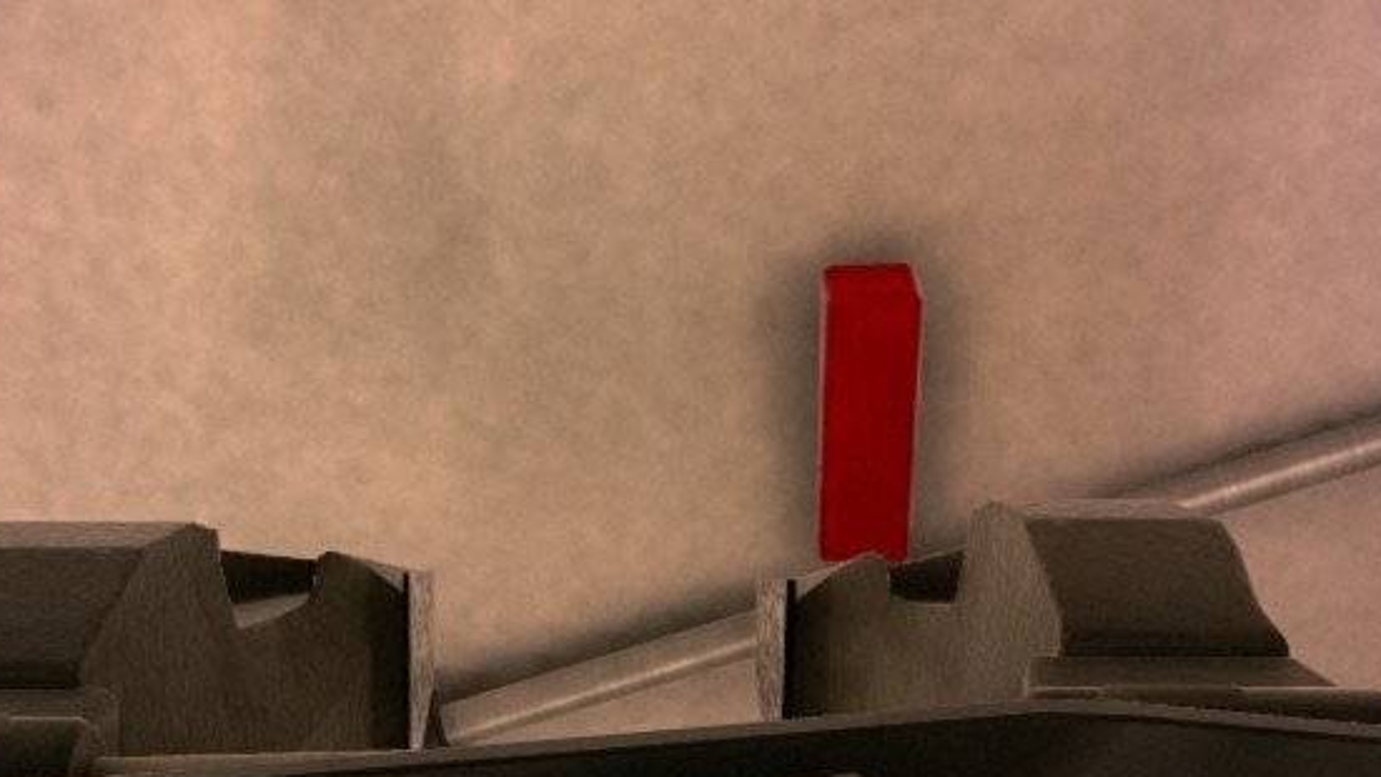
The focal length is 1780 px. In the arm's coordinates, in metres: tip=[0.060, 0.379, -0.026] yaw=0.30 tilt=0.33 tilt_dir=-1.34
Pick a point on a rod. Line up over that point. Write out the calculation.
Rod: at (698, 647)
Going straight down, the gripper lands at: (608, 404)
Gap right in the image ≈ 0.012 m
Gap up in the image ≈ -0.032 m
Image right, in the arm's axes = (cos(yaw), sin(yaw)) = (cos(0.30), sin(0.30)) = (0.955, 0.296)
Image up, in the arm's axes = (-sin(yaw), cos(yaw)) = (-0.296, 0.955)
Move = gap right × image right + gap up × image up = 0.012 × (0.955, 0.296) + (-0.032) × (-0.296, 0.955) = (0.021, -0.027) m
Target = tip + move = (0.060, 0.379) + (0.021, -0.027) = (0.081, 0.352) m
Distance to move = √(0.021² + (-0.027)²) = 0.034 m
Already lined up (within 0.02 m)? 0.034 ≥ 0.02, so no
